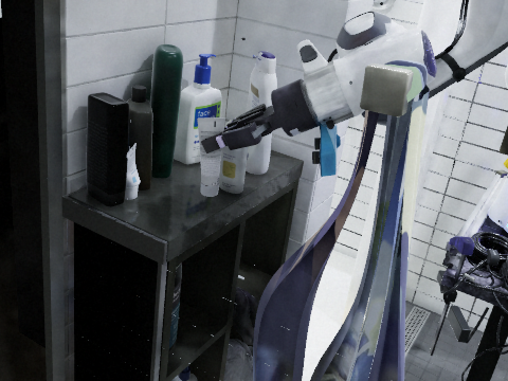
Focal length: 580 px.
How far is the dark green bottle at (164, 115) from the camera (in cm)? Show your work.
Actual size ≈ 20.7 cm
Edge pixels: (161, 164), (169, 44)
Apparent size = √((169 − 161)² + (164 − 44)²) = 120 px
Depth = focal length × actual size ÷ apparent size = 580 × 20.7 ÷ 120 = 100.0 cm
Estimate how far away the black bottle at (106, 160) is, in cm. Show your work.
Actual size ≈ 17.5 cm
Edge pixels: (105, 206), (108, 94)
Apparent size = √((108 − 105)² + (206 − 94)²) = 112 px
Depth = focal length × actual size ÷ apparent size = 580 × 17.5 ÷ 112 = 90.6 cm
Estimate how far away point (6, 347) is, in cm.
196.7
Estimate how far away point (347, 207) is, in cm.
75.3
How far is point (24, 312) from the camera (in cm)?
197.2
